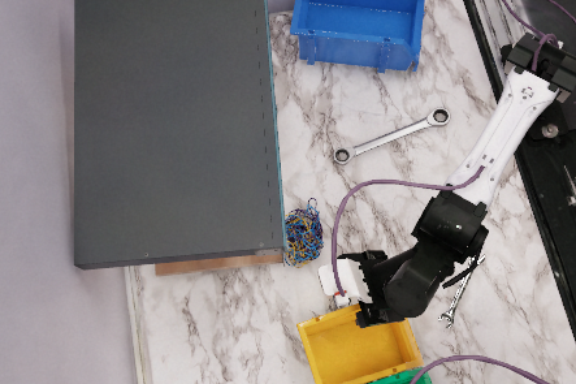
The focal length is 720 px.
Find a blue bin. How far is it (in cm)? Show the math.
Position in the image: (382, 11)
Endpoints: (294, 11), (422, 25)
Size in pixels = √((422 - 294)² + (25 - 11)²) = 129 px
Actual size ≈ 24.6 cm
Distance = focal length × actual size / size in pixels = 720 × 24.6 / 129 = 137.3 cm
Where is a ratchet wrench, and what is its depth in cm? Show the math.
Position in the image: (427, 121)
Endpoints: (333, 159), (449, 113)
Size in pixels = √((449 - 333)² + (159 - 113)²) = 125 px
Actual size ≈ 23.5 cm
Distance = focal length × actual size / size in pixels = 720 × 23.5 / 125 = 135.4 cm
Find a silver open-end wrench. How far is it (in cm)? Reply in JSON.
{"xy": [467, 277], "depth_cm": 123.7}
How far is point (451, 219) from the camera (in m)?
0.927
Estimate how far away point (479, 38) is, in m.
1.419
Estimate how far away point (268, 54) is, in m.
1.043
